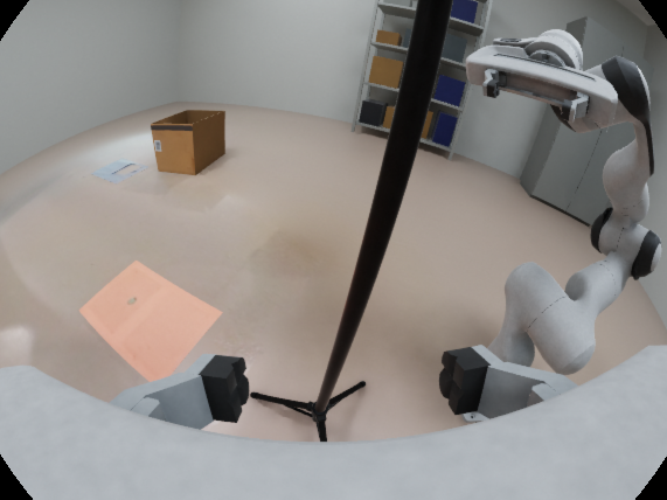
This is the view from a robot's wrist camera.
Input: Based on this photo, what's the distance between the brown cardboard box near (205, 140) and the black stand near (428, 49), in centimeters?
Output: Around 154.4 centimeters
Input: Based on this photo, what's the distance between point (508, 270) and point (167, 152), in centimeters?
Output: Around 188.7 centimeters
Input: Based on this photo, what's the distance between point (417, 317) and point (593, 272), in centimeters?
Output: Around 53.7 centimeters
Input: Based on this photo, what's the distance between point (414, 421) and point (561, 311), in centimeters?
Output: Around 41.3 centimeters
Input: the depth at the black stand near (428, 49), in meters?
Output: Around 0.113 meters
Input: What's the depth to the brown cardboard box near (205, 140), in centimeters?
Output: Around 133.9 centimeters
